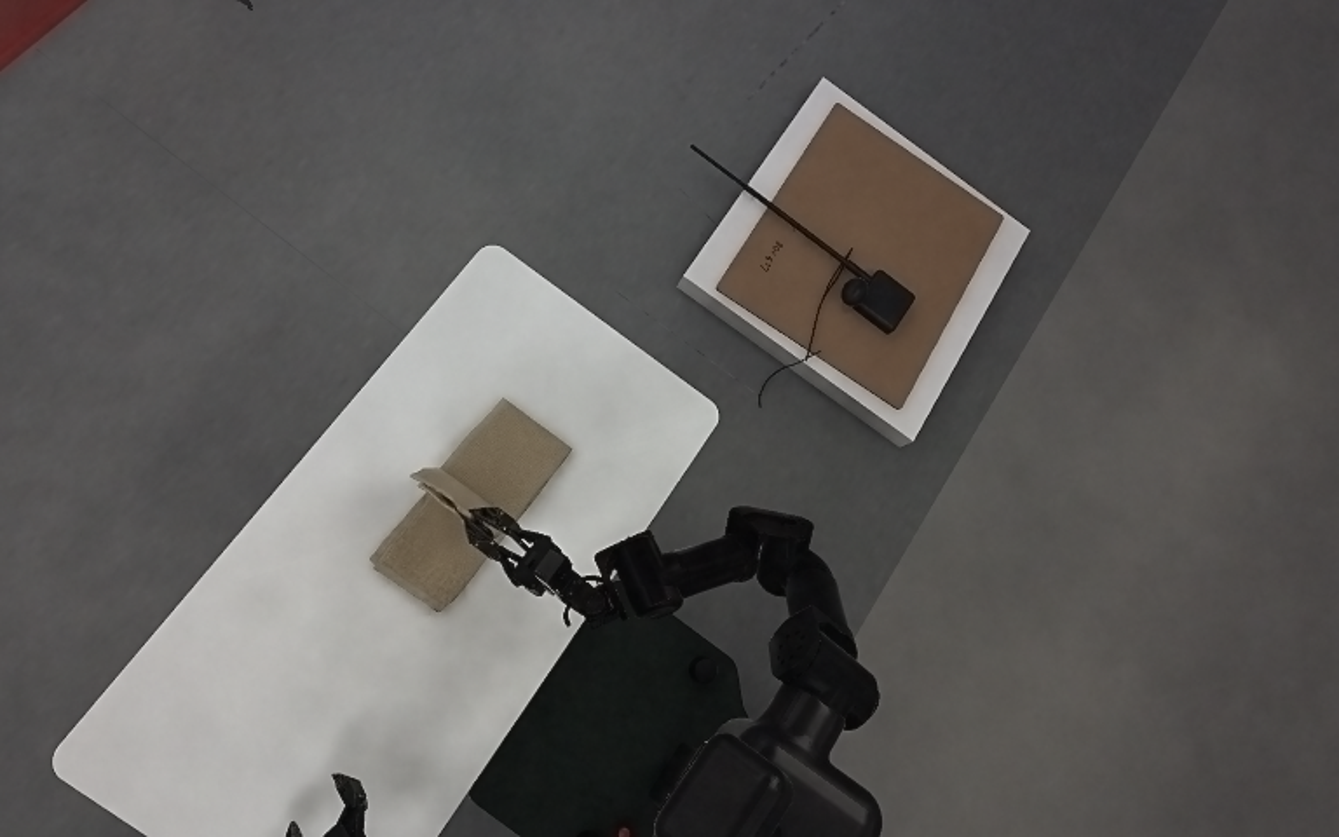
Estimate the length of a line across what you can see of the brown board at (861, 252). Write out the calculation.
Real size ≈ 67.7 cm
Endpoints: (774, 195), (953, 312)
Size in the image = √((953 - 774)² + (312 - 195)²) = 214 px
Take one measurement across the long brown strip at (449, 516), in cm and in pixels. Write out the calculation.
Real size ≈ 39.4 cm
Endpoints: (396, 584), (528, 417)
Size in the image = √((528 - 396)² + (584 - 417)²) = 213 px
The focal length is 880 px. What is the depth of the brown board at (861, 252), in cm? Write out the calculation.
Distance = focal length · real size / size in the image = 880 · 67.7 / 214 = 278.4 cm
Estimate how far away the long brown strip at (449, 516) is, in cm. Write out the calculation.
Distance = focal length · real size / size in the image = 880 · 39.4 / 213 = 162.8 cm
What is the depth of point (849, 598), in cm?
260.7
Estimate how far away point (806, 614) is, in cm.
121.9
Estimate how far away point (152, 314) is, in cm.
236.1
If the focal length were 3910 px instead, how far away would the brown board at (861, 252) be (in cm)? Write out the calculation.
Distance = focal length · real size / size in the image = 3910 · 67.7 / 214 = 1236.9 cm
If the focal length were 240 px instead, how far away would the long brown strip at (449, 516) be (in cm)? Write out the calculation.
Distance = focal length · real size / size in the image = 240 · 39.4 / 213 = 44.4 cm
